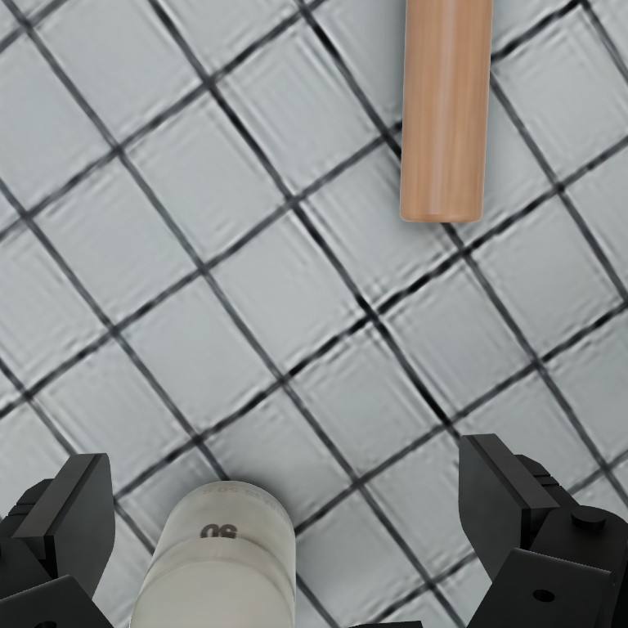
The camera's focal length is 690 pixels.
### So is pixel x=172, y=31 further from the camera than 18 in, would you say?
no

### Quick one: depth of pixel x=105, y=228? Reply in plain English.
Roughly 9.1 in.

### What distance separates pixel x=509, y=396 from the camera? Reply in plain English.
Its depth is about 9.6 in.

### Can you tell how far the wooden rod @ x=463, y=67 is from the camera? Reply in plain English.
I'd say 7.9 in.

